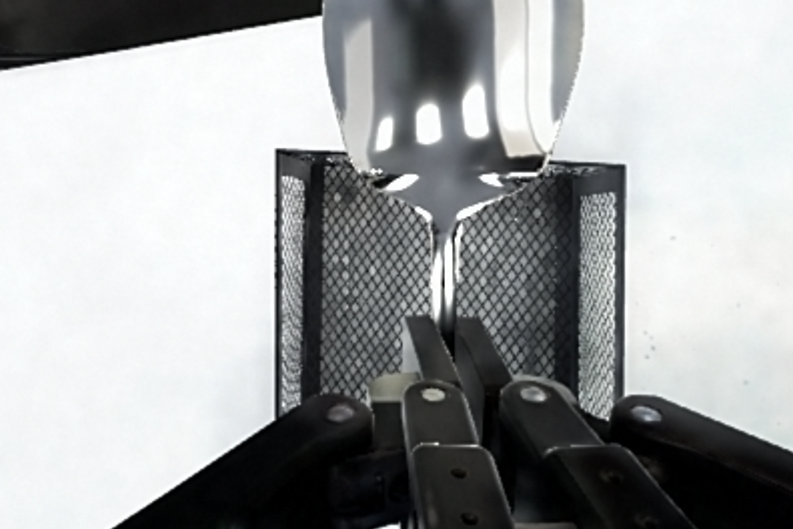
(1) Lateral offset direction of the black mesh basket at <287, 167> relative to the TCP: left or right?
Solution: Looks like left.
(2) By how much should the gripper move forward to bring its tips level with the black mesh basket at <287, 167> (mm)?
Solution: Roughly 53 mm.
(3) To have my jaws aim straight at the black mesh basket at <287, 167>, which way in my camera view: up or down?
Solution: Go up.
